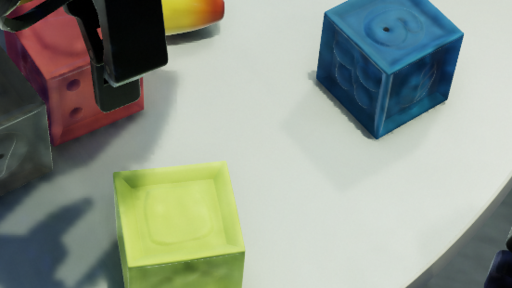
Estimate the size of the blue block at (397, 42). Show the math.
Real size ≈ 7.5 cm
Opposite edges: (339, 102), (434, 6)
Size in the image = √((434 - 339)² + (102 - 6)²) = 135 px
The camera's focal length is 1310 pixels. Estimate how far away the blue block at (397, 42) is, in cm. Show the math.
Distance from the camera = focal length · real size / size in the image = 1310 · 7.5 / 135 = 72.8 cm
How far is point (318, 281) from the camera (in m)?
0.656
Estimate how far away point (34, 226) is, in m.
0.655
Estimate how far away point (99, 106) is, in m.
0.645
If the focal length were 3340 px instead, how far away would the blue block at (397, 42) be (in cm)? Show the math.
Distance from the camera = focal length · real size / size in the image = 3340 · 7.5 / 135 = 185.6 cm
